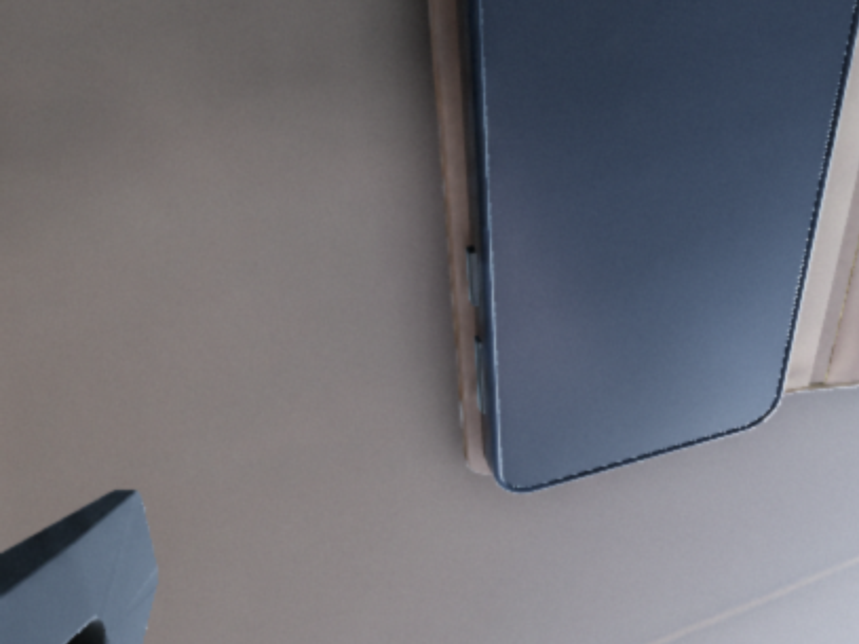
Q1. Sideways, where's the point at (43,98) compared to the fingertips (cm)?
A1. left 7.8 cm

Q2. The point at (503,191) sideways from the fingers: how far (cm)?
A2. left 0.3 cm

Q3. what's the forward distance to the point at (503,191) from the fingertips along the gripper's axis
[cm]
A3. roughly 8.1 cm

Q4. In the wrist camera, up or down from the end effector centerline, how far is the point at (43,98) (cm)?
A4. up 3.4 cm

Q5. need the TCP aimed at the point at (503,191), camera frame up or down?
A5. up

